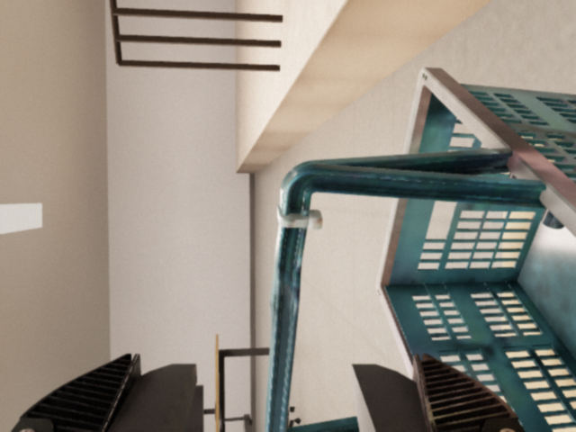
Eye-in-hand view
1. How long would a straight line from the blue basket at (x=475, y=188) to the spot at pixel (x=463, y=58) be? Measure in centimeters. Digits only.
138.0
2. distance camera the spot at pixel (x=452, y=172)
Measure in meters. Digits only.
0.244
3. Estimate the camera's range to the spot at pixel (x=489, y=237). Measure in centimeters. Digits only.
133.3
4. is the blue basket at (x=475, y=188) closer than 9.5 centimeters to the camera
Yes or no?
no
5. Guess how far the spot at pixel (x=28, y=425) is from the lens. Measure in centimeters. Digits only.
13.6
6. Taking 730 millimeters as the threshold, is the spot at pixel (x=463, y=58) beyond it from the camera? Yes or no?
yes
